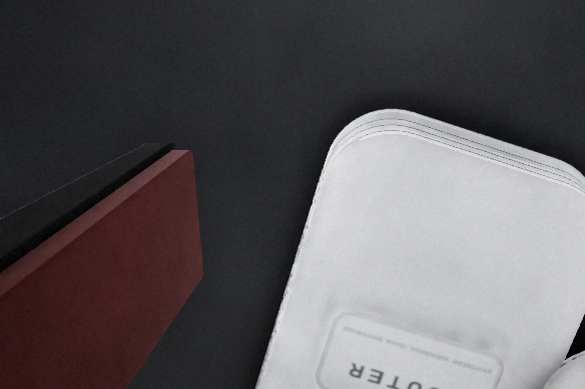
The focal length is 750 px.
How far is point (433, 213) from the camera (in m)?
0.16
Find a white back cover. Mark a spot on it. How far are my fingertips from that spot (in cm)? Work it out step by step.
Where the fingertips would meet: pixel (418, 201), depth: about 12.5 cm
White back cover: pixel (382, 272), depth: about 16.1 cm
Ahead = object depth - fingertip depth = 16.1 - 12.5 = 3.6 cm
Right of the fingertips: about -0.6 cm
Down from the fingertips: about 1.5 cm
Distance = sqrt(ahead^2 + right^2 + down^2) = sqrt(3.6^2 + (-0.6)^2 + 1.5^2) = 3.9 cm
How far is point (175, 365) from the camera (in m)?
0.19
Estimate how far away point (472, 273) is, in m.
0.16
